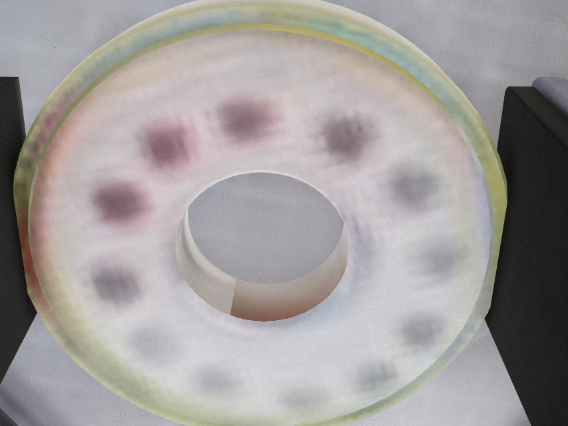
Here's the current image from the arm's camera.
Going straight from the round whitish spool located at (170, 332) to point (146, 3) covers 7 cm.
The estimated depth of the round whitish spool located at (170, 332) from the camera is 9 cm.
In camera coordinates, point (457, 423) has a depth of 17 cm.
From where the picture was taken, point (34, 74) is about 14 cm away.
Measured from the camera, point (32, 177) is 9 cm away.
